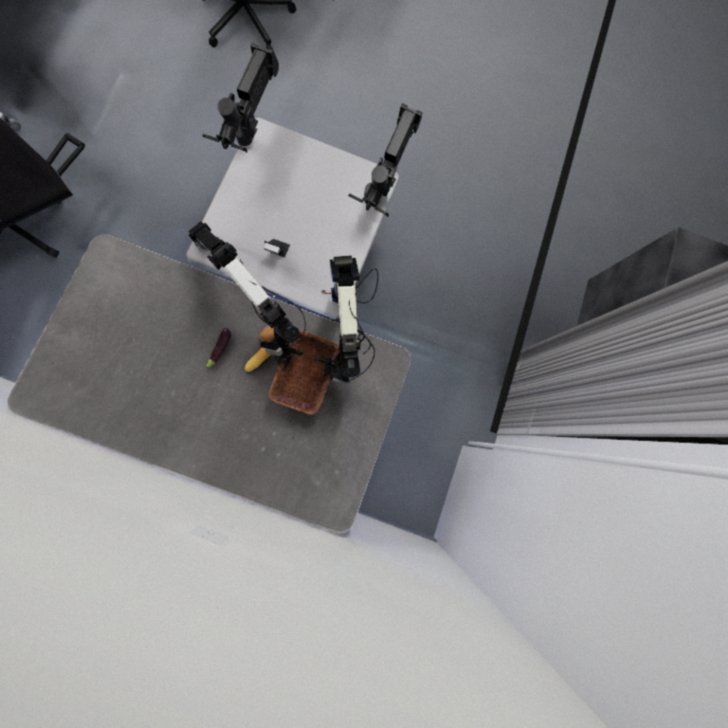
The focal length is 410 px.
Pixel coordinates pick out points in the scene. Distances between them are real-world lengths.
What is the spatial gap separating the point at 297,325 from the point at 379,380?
405 mm

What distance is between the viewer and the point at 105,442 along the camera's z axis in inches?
60.81

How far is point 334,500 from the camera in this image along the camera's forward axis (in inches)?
62.33

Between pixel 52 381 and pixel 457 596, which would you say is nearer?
pixel 457 596

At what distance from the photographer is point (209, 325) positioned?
1653 millimetres

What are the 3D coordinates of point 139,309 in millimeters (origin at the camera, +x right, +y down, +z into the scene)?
(-891, -217, 1639)

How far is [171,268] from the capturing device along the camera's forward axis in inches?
66.04

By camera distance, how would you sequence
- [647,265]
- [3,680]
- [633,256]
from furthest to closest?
[633,256]
[647,265]
[3,680]

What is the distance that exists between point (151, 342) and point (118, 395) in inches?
9.17

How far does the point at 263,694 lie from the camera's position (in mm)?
573

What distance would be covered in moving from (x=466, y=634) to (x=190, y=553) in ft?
2.41

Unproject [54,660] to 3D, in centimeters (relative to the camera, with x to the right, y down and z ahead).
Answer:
(-37.2, 35.6, 49.5)

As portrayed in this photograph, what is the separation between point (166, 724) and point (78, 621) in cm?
21.4

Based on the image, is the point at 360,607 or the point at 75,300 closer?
the point at 360,607

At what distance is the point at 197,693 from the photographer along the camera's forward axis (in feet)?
1.74

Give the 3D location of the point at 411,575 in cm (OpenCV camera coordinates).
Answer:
(16.5, 73.2, 142.4)

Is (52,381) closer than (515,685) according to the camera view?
No

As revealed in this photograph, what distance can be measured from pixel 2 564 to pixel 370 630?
2.229 ft

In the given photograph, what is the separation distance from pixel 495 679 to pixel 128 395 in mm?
1482

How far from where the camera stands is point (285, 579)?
988mm

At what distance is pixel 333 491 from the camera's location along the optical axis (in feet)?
5.21

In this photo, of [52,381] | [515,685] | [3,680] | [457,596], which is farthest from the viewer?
[52,381]

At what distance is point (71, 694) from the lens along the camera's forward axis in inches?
18.02
